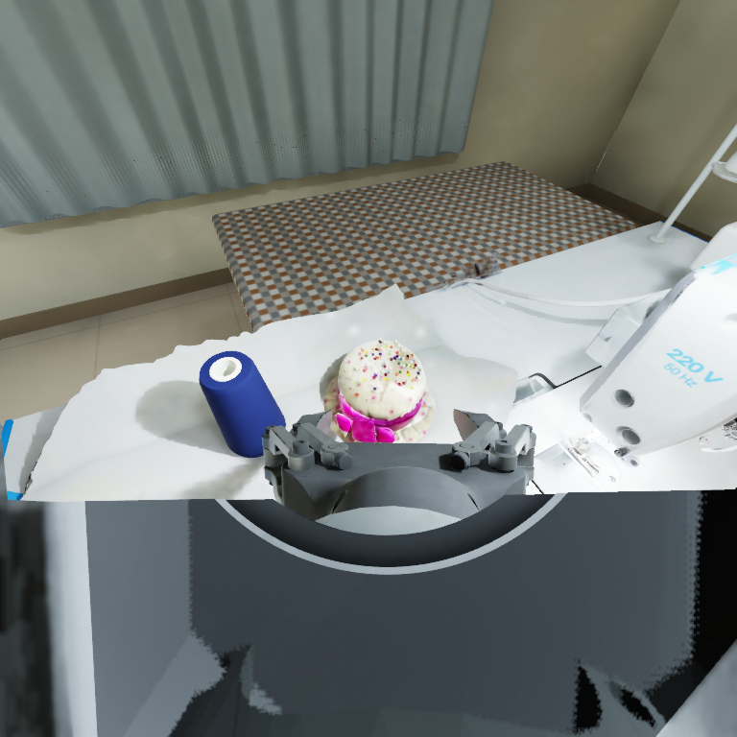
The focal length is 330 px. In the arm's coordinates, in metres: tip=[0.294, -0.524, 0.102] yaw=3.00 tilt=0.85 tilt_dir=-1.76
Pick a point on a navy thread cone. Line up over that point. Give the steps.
Navy thread cone: pixel (242, 422)
Where the gripper would land: (384, 468)
Error right in the picture ~ -0.124 m
Error up in the picture ~ 0.010 m
Picture right, in the arm's axes = (cos(yaw), sin(yaw)) = (cos(3.00), sin(3.00)) = (-0.990, 0.141)
Picture up, in the arm's axes = (-sin(yaw), cos(yaw)) = (-0.141, -0.990)
Move = error right * picture right + error up * picture up = -0.124 * (-0.990, 0.141) + 0.010 * (-0.141, -0.990) = (0.121, -0.027) m
Goal = tip + move = (0.294, -0.524) + (0.121, -0.027) = (0.415, -0.551) m
Length of the move = sqrt(0.121**2 + (-0.027)**2) = 0.124 m
Lined up before the move (within 0.02 m)? 0.124 >= 0.02, so no
